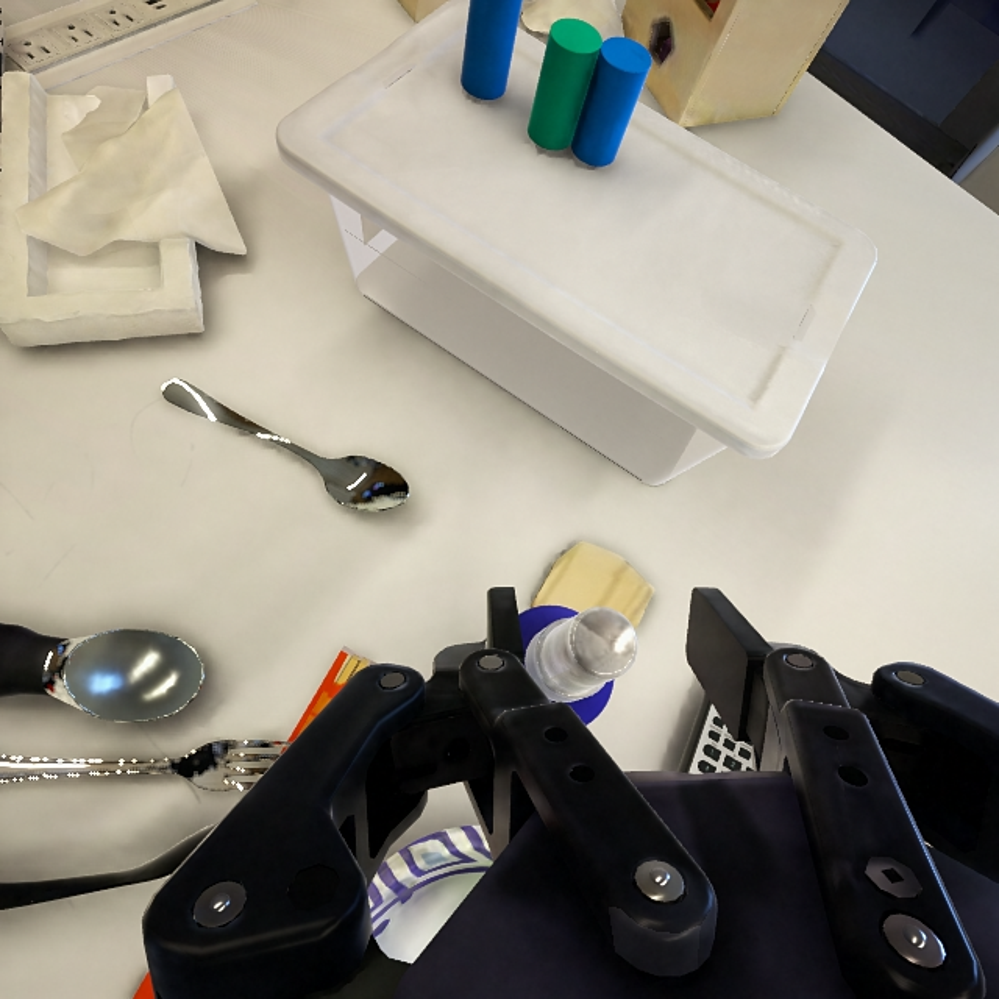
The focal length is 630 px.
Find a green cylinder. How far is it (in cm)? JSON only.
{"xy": [558, 103], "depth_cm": 36.2}
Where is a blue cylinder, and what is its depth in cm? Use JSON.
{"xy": [628, 55], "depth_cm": 34.3}
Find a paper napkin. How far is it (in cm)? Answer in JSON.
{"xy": [150, 194], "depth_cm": 43.1}
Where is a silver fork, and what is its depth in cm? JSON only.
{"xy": [203, 765], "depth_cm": 32.8}
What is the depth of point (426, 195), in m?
0.36
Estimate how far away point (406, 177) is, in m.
0.36
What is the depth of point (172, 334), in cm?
42.7
